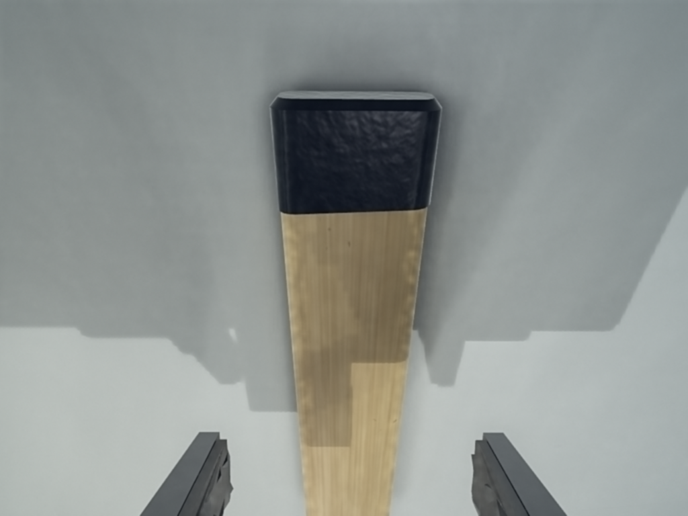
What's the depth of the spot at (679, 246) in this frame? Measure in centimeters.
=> 8.9 cm
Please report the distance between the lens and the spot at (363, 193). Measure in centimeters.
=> 7.2 cm
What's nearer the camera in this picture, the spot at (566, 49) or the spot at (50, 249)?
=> the spot at (566, 49)
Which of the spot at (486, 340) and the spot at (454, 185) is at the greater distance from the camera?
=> the spot at (486, 340)
